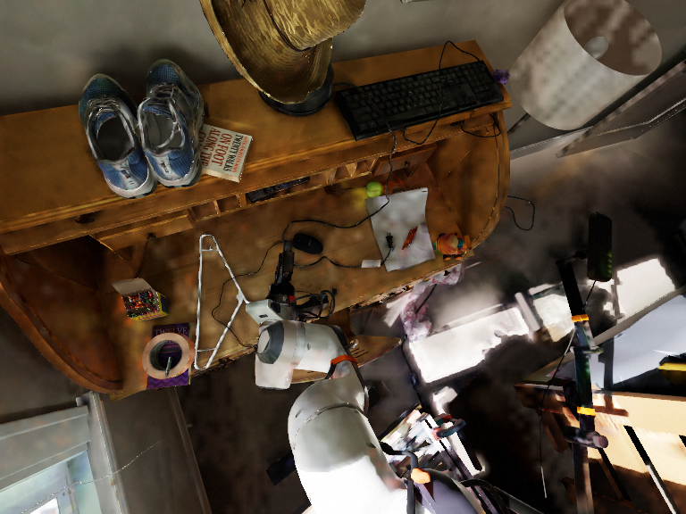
Guess how far the spot at pixel (2, 456) is from the lens.
A. 53 cm
B. 10 cm
C. 17 cm
D. 30 cm
Answer: A
Guess how far the sneaker @ (121, 163) is from the lens.
A. 79 cm
B. 55 cm
Answer: B
Guess how far the white paper sheet @ (406, 213) is from the lens.
A. 259 cm
B. 123 cm
Answer: B
Guess how far the book @ (225, 151) is from the lens.
A. 68 cm
B. 145 cm
Answer: A
Guess how far the tape roll @ (189, 355) is from the lens.
A. 40 cm
B. 87 cm
Answer: B
Guess how far the black keyboard @ (417, 104) is from the lens.
A. 160 cm
B. 82 cm
Answer: B
Guess how far the spot at pixel (436, 207) is from the lens.
A. 28 cm
B. 60 cm
C. 127 cm
Answer: C
Please tell me whether the spot at pixel (237, 327) or the orange toy car @ (445, 244) is farther from the camera.
A. the orange toy car @ (445, 244)
B. the spot at pixel (237, 327)
Answer: A
